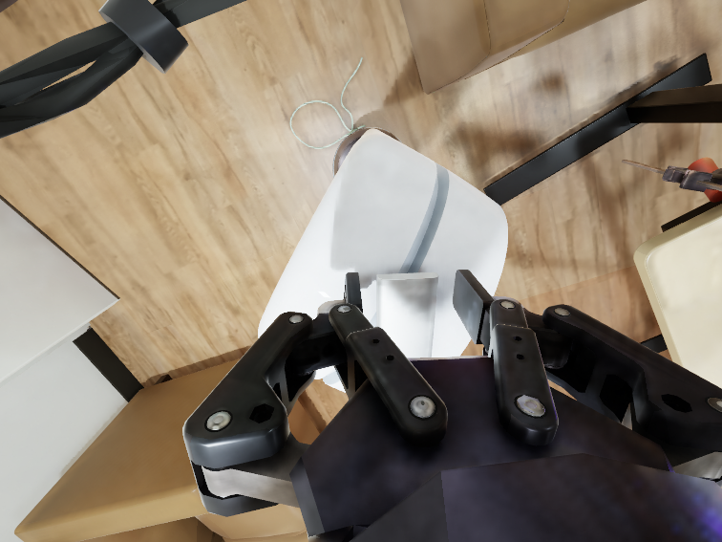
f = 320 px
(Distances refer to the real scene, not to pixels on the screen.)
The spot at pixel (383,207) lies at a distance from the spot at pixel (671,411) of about 14.4cm.
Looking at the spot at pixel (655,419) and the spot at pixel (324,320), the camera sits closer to the spot at pixel (655,419).
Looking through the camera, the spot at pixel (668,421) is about 7.9cm away.
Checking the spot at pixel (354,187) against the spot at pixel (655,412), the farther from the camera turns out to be the spot at pixel (354,187).
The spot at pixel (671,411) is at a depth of 7.9cm.
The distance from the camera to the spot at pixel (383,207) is 18.8cm.
